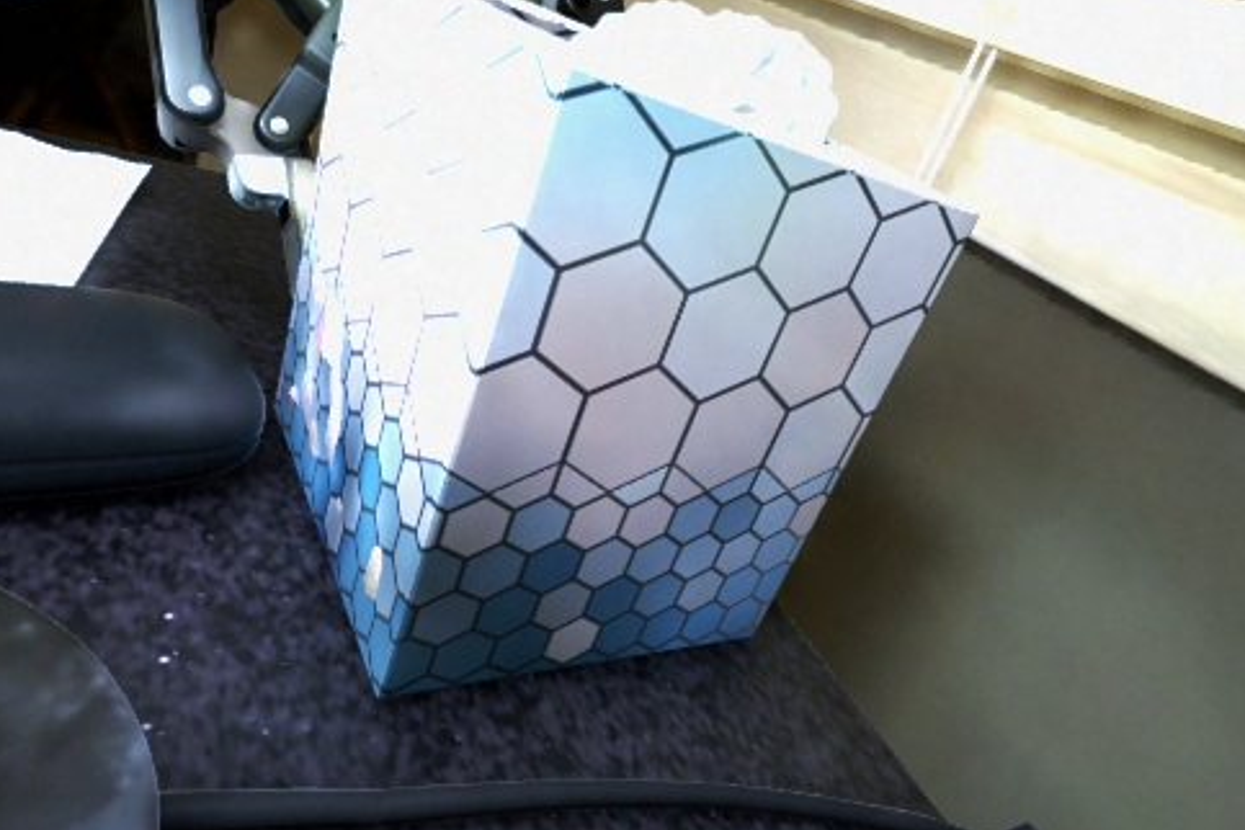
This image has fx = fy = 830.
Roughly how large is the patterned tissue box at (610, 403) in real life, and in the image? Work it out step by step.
Actual size ≈ 14.5 cm
Opposite edges: (565, 667), (679, 2)
Apparent size = √((679 - 565)² + (667 - 2)²) = 675 px
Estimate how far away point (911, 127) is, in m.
0.353
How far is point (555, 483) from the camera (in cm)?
16.2
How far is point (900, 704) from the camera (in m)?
0.356
